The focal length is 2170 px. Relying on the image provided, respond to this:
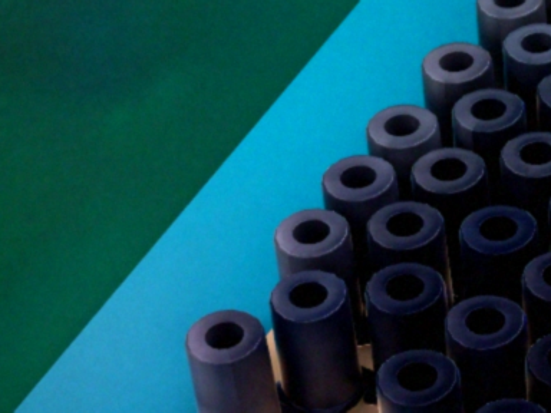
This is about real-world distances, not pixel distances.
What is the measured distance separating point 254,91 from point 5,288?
107mm

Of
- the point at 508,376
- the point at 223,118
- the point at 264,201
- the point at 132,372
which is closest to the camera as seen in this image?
the point at 508,376

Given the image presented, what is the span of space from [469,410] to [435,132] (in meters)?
0.084

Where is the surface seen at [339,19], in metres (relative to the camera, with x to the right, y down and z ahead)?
(0.020, -0.059, 0.689)

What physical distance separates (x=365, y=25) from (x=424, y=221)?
0.147 m

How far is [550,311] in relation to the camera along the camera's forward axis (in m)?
0.511

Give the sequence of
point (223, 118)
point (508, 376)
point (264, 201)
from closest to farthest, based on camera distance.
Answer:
point (508, 376) < point (264, 201) < point (223, 118)

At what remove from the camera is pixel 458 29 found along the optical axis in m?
0.662

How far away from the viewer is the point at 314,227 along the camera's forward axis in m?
0.544

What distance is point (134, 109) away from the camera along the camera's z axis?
666 mm

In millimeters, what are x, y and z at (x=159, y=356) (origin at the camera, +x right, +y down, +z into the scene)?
(-30, 39, 568)

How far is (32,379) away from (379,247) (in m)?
0.108

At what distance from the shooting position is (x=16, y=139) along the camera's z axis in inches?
26.04

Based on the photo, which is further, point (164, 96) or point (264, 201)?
point (164, 96)

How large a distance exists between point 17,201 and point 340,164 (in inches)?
4.83

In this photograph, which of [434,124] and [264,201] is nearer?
[434,124]

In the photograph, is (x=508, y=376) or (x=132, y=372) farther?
(x=132, y=372)

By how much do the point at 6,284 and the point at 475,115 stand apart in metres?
0.141

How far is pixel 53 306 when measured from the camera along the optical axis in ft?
1.970

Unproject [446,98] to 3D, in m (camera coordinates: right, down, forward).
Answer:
(0.046, -0.029, 0.583)

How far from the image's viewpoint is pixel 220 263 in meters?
0.593

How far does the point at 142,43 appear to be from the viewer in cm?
69.2

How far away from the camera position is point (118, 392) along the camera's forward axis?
55.9 centimetres
